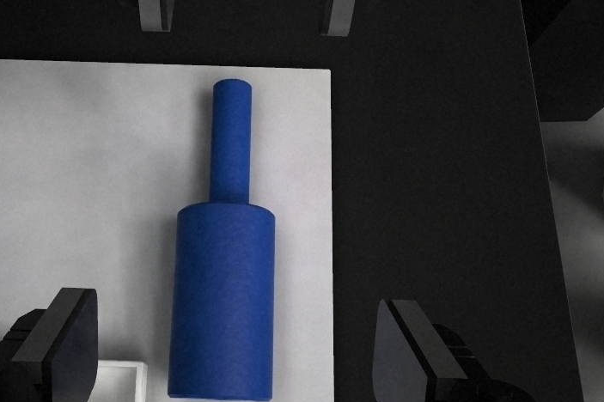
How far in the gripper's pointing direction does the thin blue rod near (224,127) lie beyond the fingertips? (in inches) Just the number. 4.2
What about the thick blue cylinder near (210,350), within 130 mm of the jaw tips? yes
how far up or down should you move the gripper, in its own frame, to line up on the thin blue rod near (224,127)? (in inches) up: 1.2
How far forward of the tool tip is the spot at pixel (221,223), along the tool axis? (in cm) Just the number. 7.1
